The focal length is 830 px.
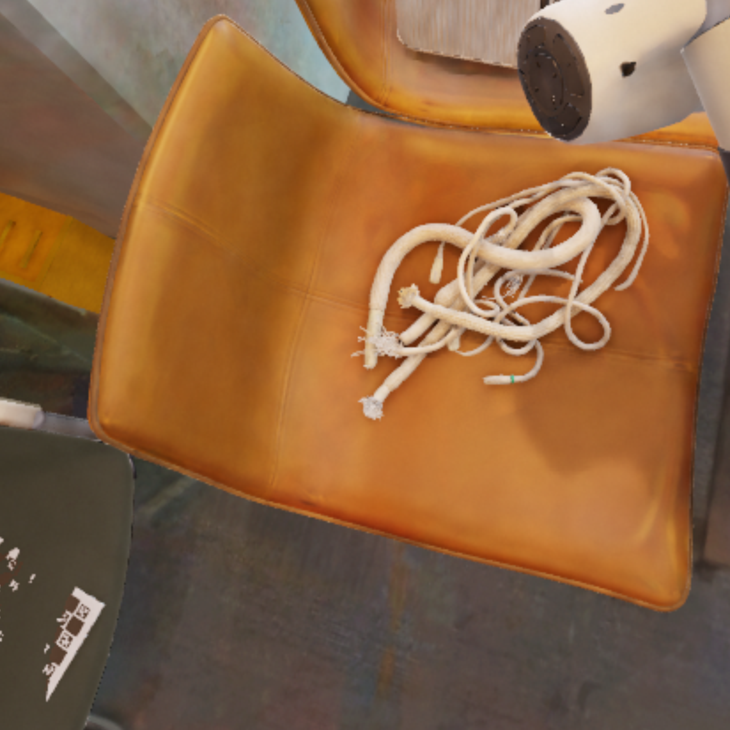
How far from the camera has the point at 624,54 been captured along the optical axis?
0.386 metres

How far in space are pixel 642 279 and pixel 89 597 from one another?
0.813 meters

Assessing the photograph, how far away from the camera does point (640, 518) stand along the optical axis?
78.8 centimetres

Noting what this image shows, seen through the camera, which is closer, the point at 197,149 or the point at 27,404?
the point at 197,149

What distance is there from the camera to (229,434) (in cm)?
76.5

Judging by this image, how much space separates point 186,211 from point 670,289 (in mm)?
485

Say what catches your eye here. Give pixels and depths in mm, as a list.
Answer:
- braided white rope [507,332]: 823 mm
- tan leather chair [295,185]: 819 mm
- yellow slotted slab [78,256]: 1486 mm

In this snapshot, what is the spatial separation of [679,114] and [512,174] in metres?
0.415

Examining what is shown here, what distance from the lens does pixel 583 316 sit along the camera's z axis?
0.843 metres

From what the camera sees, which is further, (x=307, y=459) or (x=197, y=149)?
(x=307, y=459)

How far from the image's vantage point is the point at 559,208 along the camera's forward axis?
0.833m

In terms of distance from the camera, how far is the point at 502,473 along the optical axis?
0.824 m

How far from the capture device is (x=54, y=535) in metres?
1.165

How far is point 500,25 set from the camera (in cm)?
79.6

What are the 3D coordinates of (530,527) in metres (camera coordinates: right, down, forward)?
(0.156, 0.149, 0.800)

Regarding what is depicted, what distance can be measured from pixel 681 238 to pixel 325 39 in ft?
1.352

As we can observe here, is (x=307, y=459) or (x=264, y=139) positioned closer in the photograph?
(x=264, y=139)

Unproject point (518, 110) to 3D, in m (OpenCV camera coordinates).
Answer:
(0.166, -0.274, 0.858)
